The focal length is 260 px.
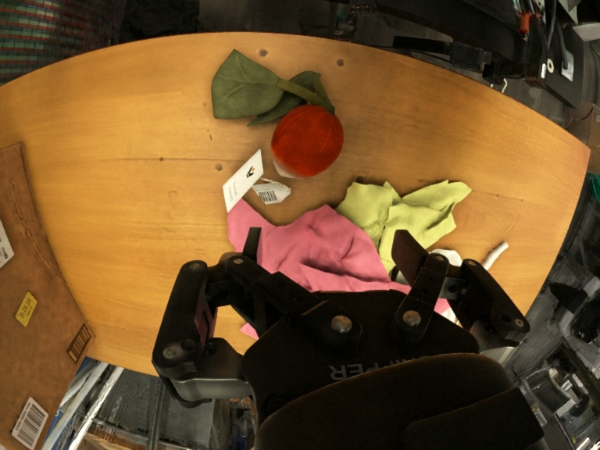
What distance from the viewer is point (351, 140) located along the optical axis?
0.269 m

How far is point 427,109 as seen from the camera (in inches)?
10.07

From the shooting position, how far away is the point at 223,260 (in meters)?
0.122

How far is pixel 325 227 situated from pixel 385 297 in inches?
7.20

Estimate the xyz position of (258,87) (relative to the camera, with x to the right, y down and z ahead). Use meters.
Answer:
(-0.040, -0.132, 0.225)

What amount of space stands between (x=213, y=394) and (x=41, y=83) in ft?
1.430

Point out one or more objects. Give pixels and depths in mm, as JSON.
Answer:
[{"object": "radish plush toy", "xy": [303, 131], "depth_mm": 208}]

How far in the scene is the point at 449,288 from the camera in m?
0.120

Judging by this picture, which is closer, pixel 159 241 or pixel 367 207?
pixel 367 207

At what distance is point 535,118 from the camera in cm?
25.6

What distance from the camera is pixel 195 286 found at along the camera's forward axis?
9.5 centimetres

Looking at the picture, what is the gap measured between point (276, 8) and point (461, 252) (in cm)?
112.1

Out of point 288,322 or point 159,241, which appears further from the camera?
point 159,241

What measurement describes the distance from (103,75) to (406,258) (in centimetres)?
36.1

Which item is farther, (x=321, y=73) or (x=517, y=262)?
(x=517, y=262)

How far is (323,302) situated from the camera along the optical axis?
8.5cm

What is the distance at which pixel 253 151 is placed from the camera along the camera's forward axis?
269 mm

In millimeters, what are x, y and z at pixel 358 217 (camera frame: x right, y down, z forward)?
(62, -8, 276)
